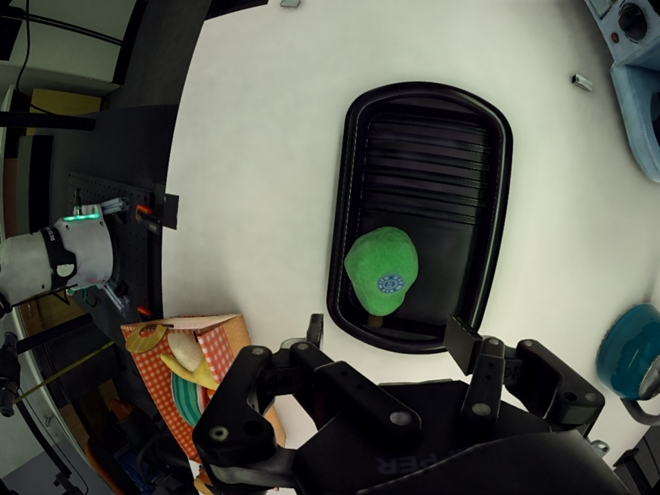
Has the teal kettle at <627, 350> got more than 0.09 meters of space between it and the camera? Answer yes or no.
Yes.
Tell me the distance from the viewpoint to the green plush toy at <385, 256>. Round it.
Approximately 0.21 meters.
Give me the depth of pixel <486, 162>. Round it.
Approximately 0.23 meters.
